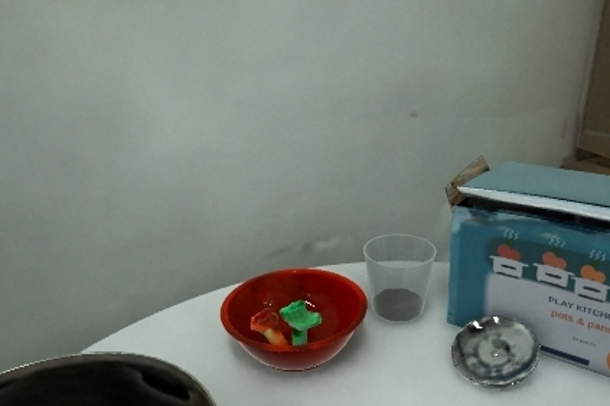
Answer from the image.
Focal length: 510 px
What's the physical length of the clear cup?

About 115 millimeters

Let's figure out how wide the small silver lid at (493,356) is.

About 92 millimeters

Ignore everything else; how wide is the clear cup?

About 74 millimeters

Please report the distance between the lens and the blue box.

About 531 millimeters

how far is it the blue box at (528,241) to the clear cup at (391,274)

About 155 millimeters

